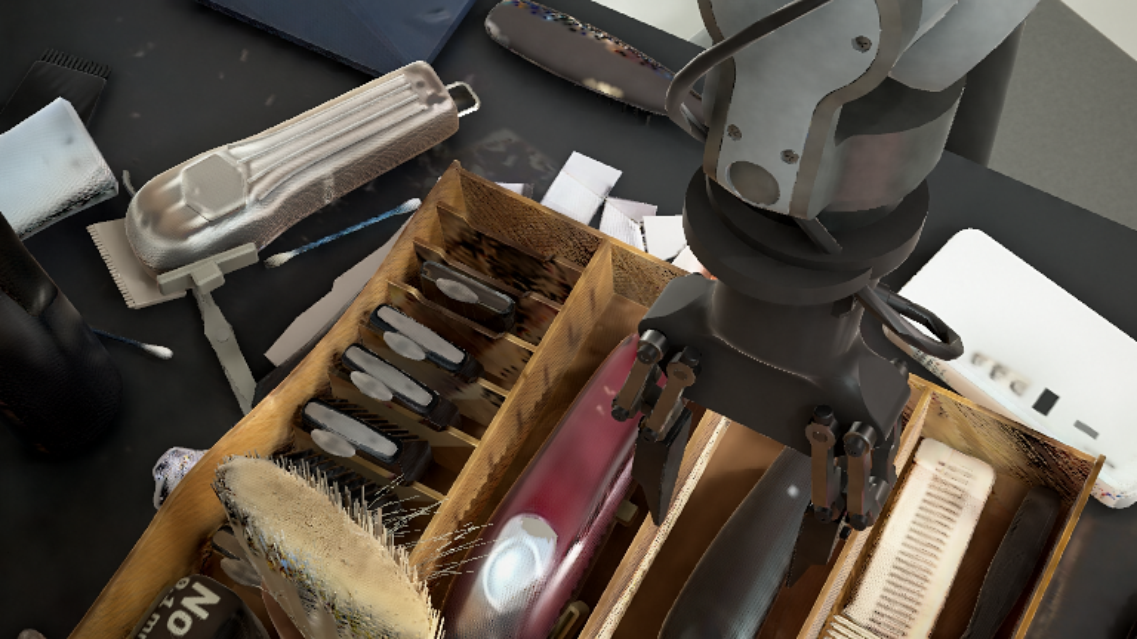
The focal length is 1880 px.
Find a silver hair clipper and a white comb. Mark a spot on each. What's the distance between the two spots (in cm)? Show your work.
Silver hair clipper: pixel (240, 216), depth ≈ 87.3 cm
White comb: pixel (893, 570), depth ≈ 81.5 cm
Difference in the image plane ≈ 33.2 cm
Depth difference = 87.3 − 81.5 = 5.8 cm
Distance = √(difference in the image plane² + depth difference²) = √(33.2² + 5.8²) = 33.7 cm
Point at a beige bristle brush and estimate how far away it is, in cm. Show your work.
Position in the image: (308, 565)
Opposite edges: (260, 577), (381, 524)
Apparent span = √((381 − 260)² + (577 − 524)²) = 132 px
Actual span ≈ 4.7 cm
Distance = focal length × actual span ÷ apparent span = 1880 × 4.7 ÷ 132 = 66.9 cm
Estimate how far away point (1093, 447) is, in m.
0.819
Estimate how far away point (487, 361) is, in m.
0.863
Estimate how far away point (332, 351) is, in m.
0.822
